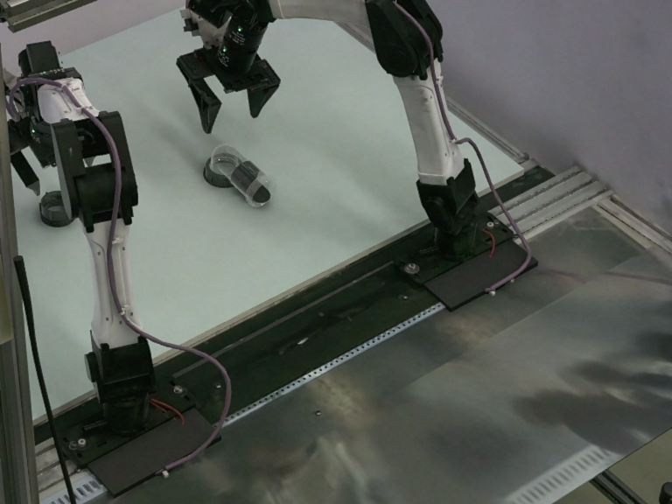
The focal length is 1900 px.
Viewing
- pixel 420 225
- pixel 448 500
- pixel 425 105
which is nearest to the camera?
pixel 448 500

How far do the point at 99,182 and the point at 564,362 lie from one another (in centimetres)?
77.8

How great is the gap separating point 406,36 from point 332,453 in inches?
23.70

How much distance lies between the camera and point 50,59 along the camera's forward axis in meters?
2.728

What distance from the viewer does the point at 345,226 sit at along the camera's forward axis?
3.022 metres

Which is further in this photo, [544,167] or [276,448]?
[544,167]

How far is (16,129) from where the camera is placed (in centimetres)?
282.7

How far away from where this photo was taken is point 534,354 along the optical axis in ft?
9.274

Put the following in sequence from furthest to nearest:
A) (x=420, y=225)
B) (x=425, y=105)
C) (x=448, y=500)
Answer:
(x=420, y=225) → (x=425, y=105) → (x=448, y=500)

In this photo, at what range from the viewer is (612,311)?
2.902 m

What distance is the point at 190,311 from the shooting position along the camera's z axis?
286.3 centimetres

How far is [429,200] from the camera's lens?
9.438ft

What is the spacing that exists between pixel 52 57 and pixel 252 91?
0.372 metres

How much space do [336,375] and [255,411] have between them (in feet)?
0.452

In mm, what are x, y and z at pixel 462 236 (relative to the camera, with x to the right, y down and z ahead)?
(194, -23, 2921)

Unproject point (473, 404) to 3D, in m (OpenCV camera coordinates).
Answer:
(0.199, 0.220, 2.747)

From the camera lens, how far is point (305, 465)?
264.8cm

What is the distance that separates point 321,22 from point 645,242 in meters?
0.769

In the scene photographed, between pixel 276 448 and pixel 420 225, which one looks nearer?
pixel 276 448

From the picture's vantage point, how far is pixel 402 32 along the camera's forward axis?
2715 millimetres

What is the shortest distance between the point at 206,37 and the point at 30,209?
1.283ft

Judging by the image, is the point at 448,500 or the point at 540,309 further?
the point at 540,309

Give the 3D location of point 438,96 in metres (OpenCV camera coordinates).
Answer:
(0.151, -0.228, 2.799)
